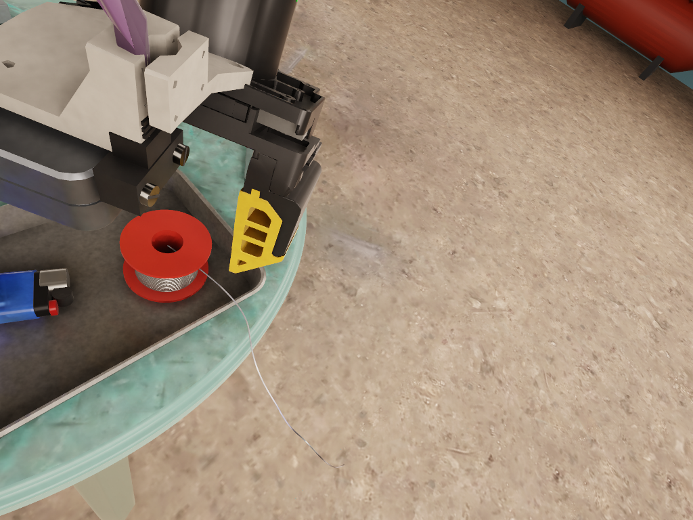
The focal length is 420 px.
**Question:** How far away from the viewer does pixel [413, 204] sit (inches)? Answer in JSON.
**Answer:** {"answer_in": 43.7}

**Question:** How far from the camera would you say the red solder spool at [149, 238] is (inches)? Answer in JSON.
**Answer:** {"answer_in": 8.9}

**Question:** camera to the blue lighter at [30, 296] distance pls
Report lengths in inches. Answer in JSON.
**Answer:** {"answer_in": 8.1}

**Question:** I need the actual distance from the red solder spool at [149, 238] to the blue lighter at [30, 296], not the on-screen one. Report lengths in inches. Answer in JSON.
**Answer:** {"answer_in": 2.4}

